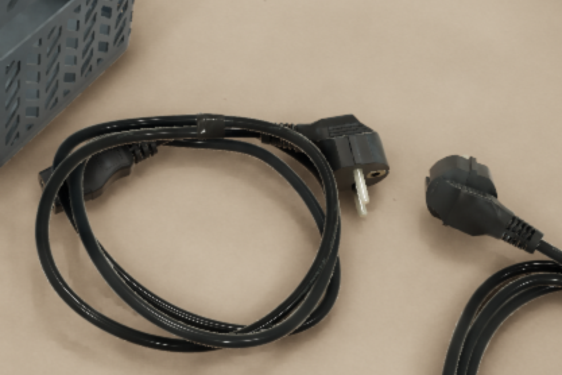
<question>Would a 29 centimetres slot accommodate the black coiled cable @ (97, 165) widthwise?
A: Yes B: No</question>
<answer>A</answer>
